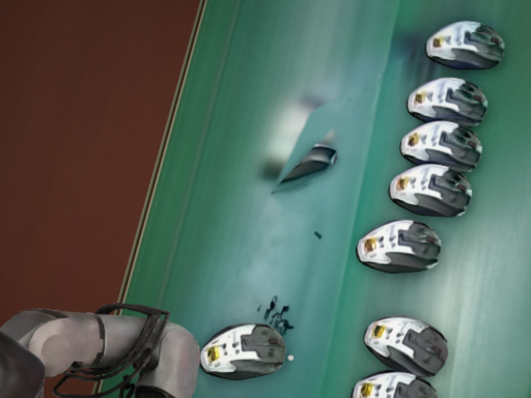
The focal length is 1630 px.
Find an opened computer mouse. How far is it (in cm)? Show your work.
Location: (240, 362)
Edges: (242, 323), (242, 379)
Apparent span = 379 - 323 = 56 px
Real span ≈ 7.6 cm
Distance = focal length · real span / apparent span = 1630 · 7.6 / 56 = 221.2 cm
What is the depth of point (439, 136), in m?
2.36
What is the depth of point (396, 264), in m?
2.27
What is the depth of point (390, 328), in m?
2.21
